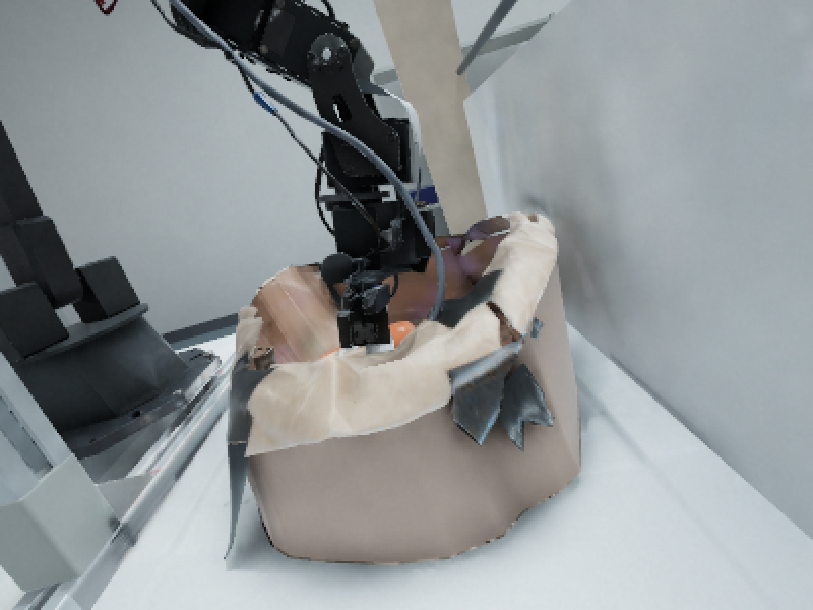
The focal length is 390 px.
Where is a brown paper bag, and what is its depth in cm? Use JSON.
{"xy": [460, 466], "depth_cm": 15.7}
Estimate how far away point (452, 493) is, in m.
0.157
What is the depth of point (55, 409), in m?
0.286
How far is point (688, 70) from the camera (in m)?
0.127
